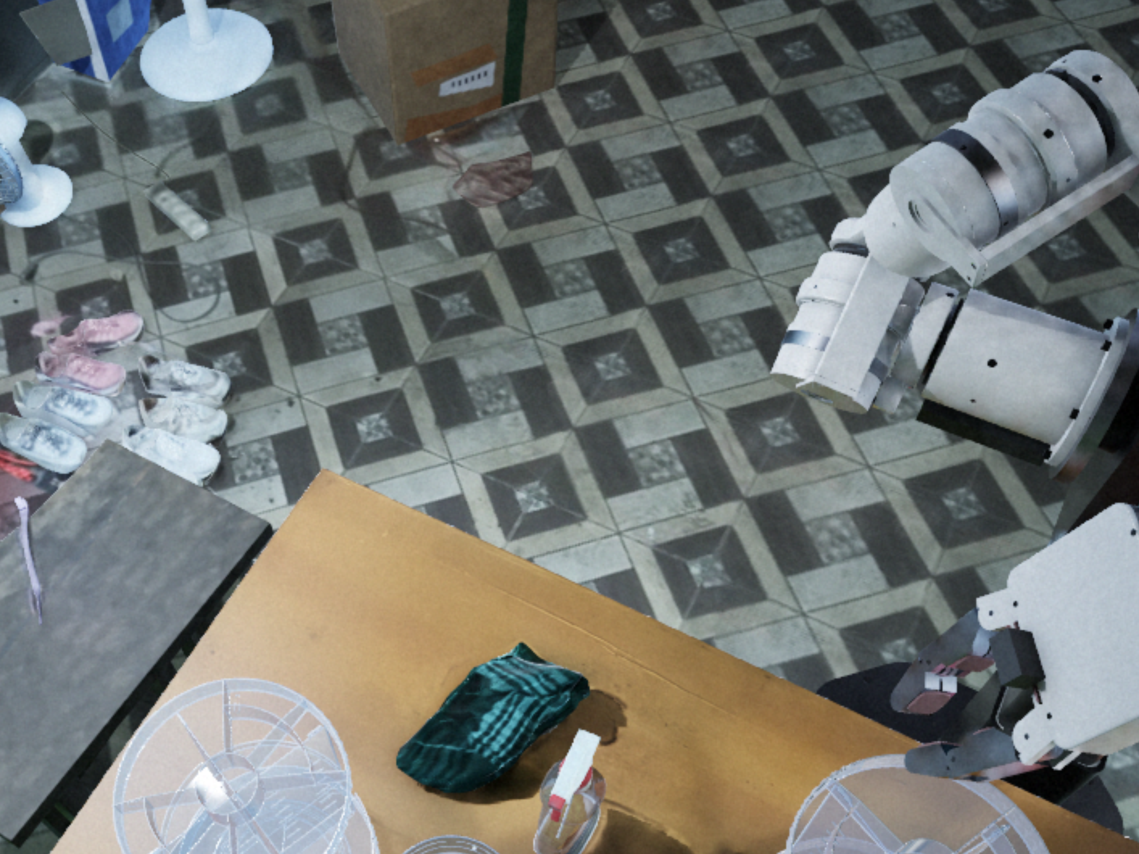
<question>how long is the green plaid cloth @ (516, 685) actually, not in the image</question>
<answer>about 0.21 meters</answer>
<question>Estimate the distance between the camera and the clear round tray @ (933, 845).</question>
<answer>about 1.10 meters</answer>
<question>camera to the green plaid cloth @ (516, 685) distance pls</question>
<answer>about 1.47 meters</answer>
